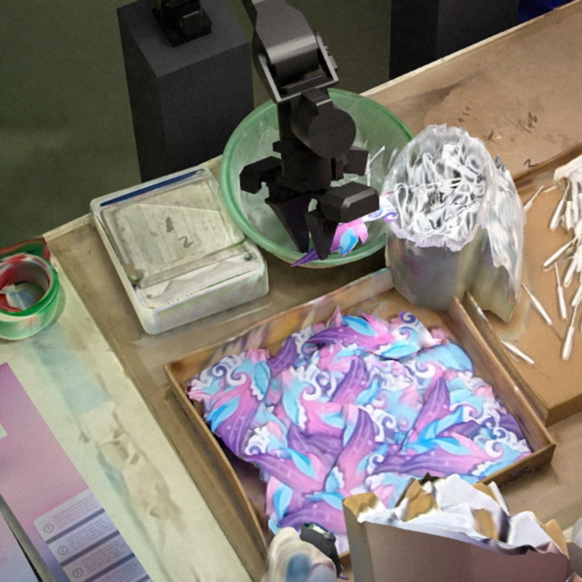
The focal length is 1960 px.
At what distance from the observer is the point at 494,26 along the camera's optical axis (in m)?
2.95

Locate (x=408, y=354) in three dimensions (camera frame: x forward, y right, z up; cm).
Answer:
(253.8, 15.2, -8.2)

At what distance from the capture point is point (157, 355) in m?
2.56

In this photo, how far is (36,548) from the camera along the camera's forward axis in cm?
228.8

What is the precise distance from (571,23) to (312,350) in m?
0.68

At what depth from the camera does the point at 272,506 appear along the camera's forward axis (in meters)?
2.40

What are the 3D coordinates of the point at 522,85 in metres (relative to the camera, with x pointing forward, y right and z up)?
(2.797, 0.330, 0.292)

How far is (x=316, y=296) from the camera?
2.61 metres

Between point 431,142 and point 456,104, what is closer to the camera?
point 431,142

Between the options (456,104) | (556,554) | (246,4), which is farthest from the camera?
(456,104)

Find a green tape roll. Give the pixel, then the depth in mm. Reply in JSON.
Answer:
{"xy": [13, 269], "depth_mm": 2597}

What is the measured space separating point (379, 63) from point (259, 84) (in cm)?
23.3

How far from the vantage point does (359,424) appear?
2467 mm

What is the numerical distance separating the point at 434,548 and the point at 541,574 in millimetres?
115

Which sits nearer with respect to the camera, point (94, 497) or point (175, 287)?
point (94, 497)

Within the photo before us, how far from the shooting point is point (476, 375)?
253.0 cm

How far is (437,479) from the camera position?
216.5 centimetres

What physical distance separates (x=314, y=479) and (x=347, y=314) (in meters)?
0.26
